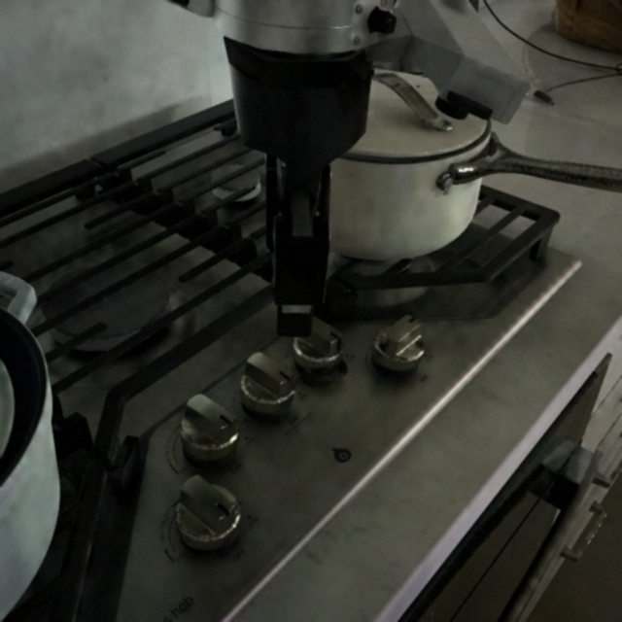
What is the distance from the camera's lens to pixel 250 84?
0.346m

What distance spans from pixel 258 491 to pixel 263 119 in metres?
0.271

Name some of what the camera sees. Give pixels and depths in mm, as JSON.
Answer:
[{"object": "stove knob", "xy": [211, 530], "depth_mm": 456}, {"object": "black cable", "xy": [536, 93], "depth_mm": 1119}, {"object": "stove grate", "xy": [90, 480], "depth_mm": 470}]

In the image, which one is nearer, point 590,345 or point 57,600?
point 57,600

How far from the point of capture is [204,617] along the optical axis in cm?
43.7

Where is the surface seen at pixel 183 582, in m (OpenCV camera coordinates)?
(-0.081, 0.171, 0.453)

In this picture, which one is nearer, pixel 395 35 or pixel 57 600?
pixel 395 35

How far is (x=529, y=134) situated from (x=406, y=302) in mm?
425

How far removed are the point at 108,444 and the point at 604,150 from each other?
0.785 metres

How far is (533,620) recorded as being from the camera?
4.705ft

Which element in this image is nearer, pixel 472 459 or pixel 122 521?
pixel 122 521

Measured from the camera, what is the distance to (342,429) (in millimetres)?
557

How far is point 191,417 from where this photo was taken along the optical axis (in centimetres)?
51.5

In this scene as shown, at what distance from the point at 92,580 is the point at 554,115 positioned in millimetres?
907

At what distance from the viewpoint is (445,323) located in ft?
2.165

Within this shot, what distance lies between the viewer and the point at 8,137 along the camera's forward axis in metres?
0.808

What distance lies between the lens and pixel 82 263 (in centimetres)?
78.0

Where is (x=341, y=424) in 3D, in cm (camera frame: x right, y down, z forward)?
(2.4, 8.8, 56.0)
